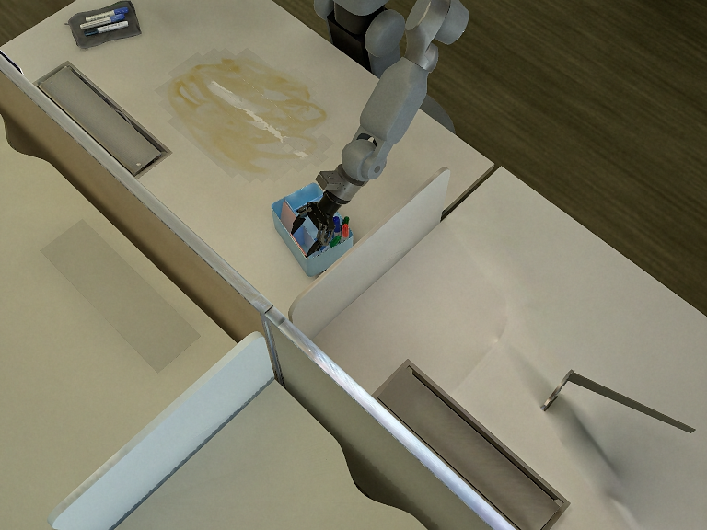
is point (103, 410) closer than 89 cm to the camera
a. Yes
b. No
Answer:
b
is the dark strip @ (599, 389) closer than 90 cm to the camera
a. No
b. Yes
Answer:
a
is point (181, 101) closer than 540 cm to the camera
a. Yes
b. No
Answer:
a
is the grey cleaning cloth @ (74, 22) closer than 100 cm to the camera
a. No
b. Yes
Answer:
a
is the cable hatch lid @ (128, 137) closer than 300 cm to the camera
a. No
b. Yes
Answer:
b
is point (132, 52) closer than 120 cm to the camera
a. Yes
b. No
Answer:
b
